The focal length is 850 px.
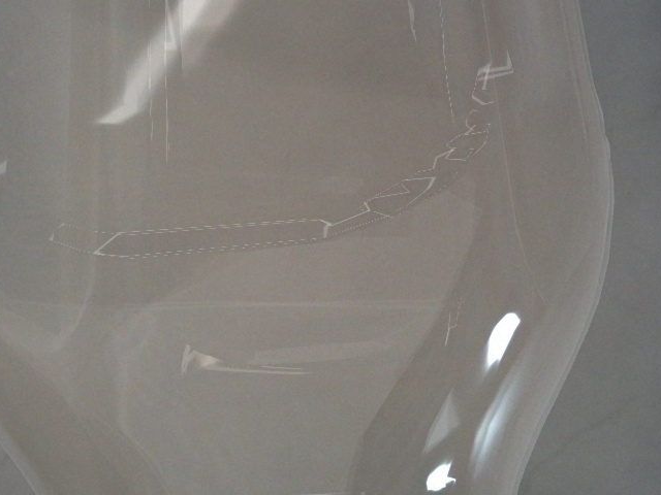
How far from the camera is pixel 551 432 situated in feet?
0.609

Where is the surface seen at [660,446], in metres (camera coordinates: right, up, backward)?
(0.069, -0.042, -0.180)

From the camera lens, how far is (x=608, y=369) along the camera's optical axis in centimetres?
18.3

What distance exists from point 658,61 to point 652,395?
7.1cm

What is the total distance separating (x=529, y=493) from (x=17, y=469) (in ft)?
0.429

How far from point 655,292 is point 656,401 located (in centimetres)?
2.3

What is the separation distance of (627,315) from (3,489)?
0.163 meters

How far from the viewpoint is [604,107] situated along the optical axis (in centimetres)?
18.4

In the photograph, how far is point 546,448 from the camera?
186 millimetres

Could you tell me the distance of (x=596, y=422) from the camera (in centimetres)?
18.3

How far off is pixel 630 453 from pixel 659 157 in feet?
0.207

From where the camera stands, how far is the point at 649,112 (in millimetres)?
182

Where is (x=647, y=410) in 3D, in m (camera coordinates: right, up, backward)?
(0.067, -0.035, -0.181)

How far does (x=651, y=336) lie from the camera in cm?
18.1

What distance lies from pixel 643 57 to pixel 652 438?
8.1cm

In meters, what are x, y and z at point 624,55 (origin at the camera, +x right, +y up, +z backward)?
(0.063, 0.041, -0.184)

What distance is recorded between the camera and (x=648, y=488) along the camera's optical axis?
180 mm

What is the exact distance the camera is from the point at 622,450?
0.596ft
